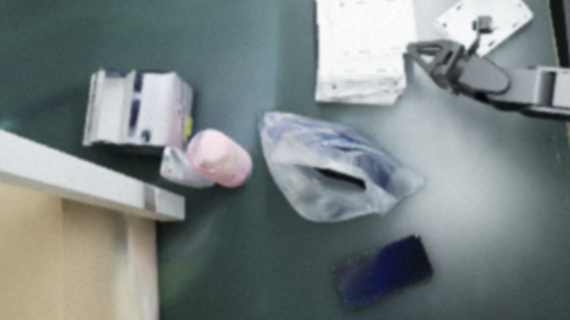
**depth of the large clear plastic bag at pixel (322, 160)
Write numbers in words.**
One hundred forty-three centimetres

**Estimate the actual length of the large clear plastic bag at pixel (322, 160). Write numbers in words.**
Twenty-seven centimetres

